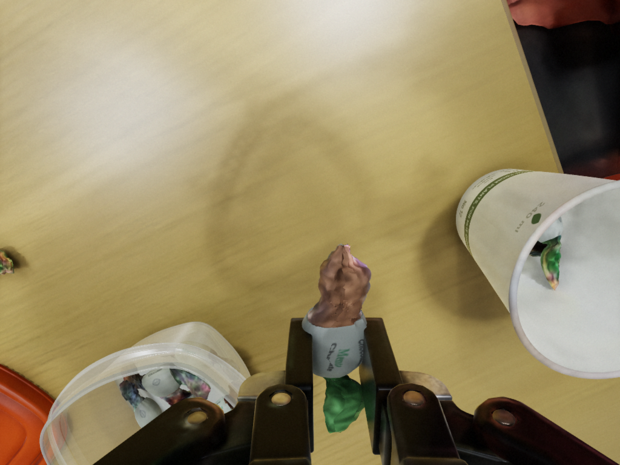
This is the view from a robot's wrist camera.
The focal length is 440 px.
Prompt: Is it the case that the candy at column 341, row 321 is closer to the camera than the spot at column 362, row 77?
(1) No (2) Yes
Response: (2) Yes

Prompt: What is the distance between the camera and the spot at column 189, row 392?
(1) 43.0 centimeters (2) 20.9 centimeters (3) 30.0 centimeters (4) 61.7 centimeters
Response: (3) 30.0 centimeters

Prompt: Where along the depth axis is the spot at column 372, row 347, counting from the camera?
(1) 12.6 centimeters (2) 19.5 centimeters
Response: (1) 12.6 centimeters

